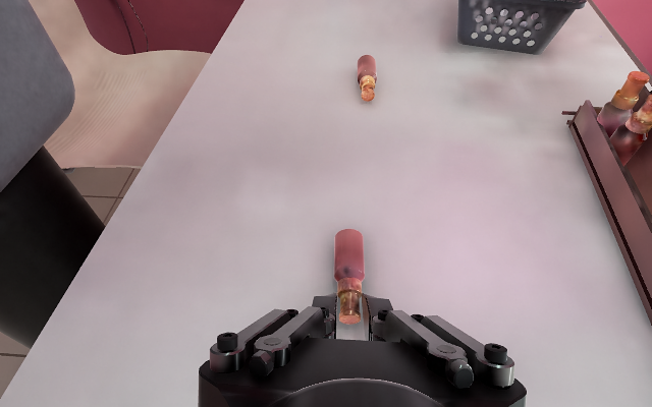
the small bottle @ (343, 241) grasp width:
0.018m
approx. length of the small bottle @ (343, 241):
0.058m
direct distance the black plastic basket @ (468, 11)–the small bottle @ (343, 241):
0.302m
